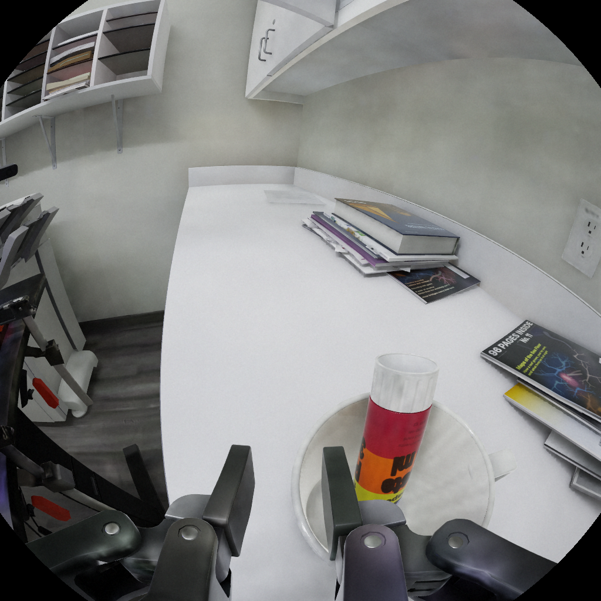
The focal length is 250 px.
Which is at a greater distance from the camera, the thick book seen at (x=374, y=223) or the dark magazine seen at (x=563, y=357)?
The thick book is more distant.
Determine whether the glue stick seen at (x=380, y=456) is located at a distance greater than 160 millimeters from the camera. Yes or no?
no
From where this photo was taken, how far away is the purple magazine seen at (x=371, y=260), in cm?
About 42.1 centimeters from the camera.
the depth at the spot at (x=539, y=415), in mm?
162 millimeters from the camera.
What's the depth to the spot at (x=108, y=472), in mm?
I'd say 673 millimeters.
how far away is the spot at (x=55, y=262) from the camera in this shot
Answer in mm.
The depth is 846 millimeters.
